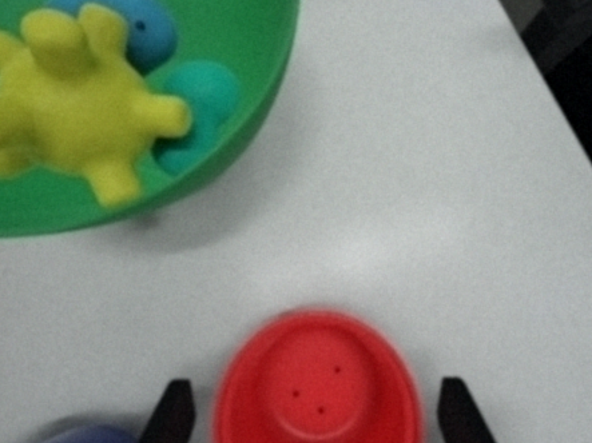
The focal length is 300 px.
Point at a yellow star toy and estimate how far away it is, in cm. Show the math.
Position in the image: (102, 118)
Edges: (49, 168), (110, 9)
Size in pixels = √((110 - 49)² + (168 - 9)²) = 170 px
Physical size ≈ 6.1 cm
Depth = focal length × physical size / size in pixels = 300 × 6.1 / 170 = 10.8 cm
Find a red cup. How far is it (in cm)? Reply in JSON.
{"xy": [289, 398], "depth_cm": 13.6}
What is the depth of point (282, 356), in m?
0.14
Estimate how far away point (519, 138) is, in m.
0.17
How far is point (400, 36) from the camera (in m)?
0.18
